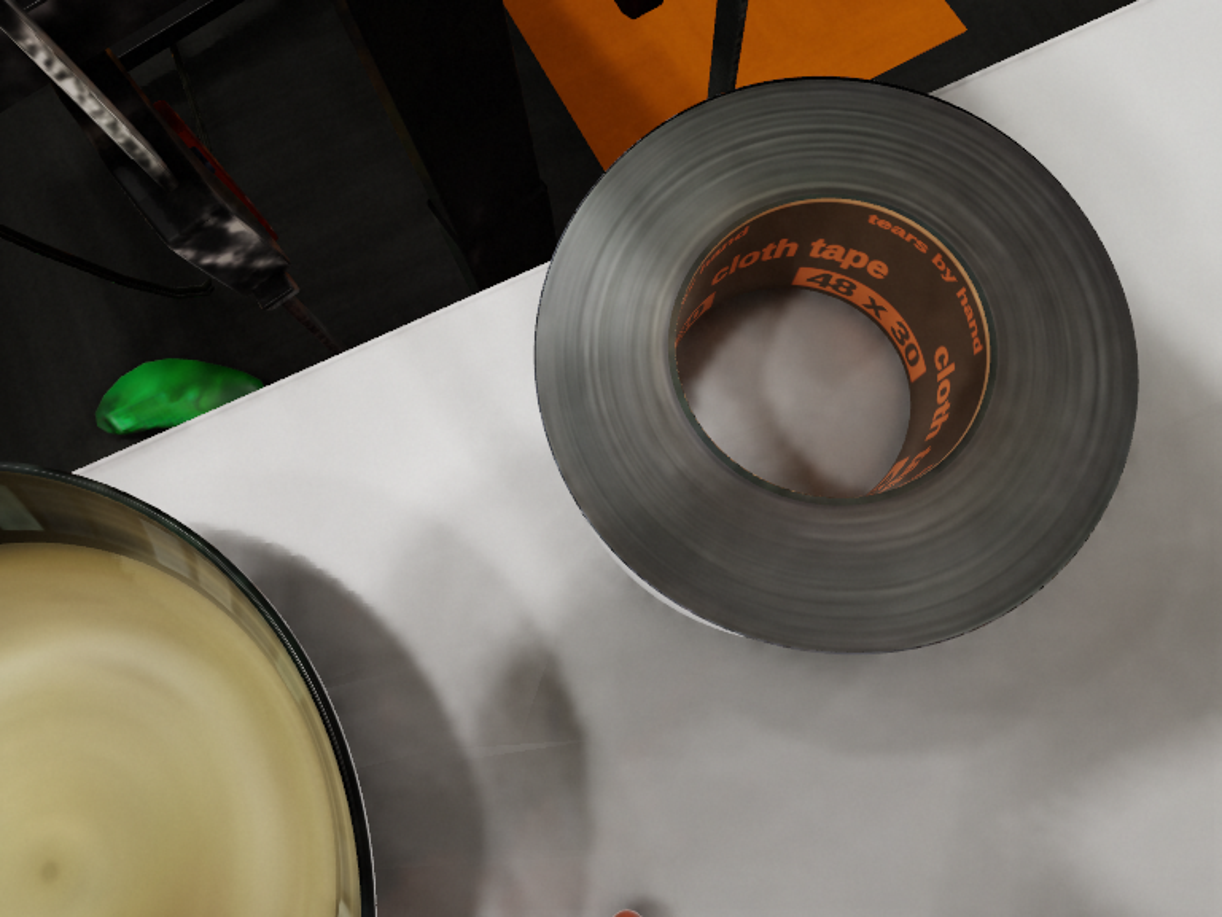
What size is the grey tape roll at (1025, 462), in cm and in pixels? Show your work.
True size ≈ 14.4 cm
Opposite edges: (534, 365), (1137, 365)
Apparent size = 1137 − 534 = 603 px
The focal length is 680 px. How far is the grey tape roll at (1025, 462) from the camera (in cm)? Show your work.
Depth = focal length × true size ÷ apparent size = 680 × 14.4 ÷ 603 = 16.2 cm
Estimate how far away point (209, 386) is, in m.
0.955
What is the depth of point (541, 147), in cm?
104.8
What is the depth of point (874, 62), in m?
1.060
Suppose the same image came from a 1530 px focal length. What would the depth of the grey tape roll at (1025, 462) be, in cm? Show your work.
Depth = focal length × true size ÷ apparent size = 1530 × 14.4 ÷ 603 = 36.5 cm
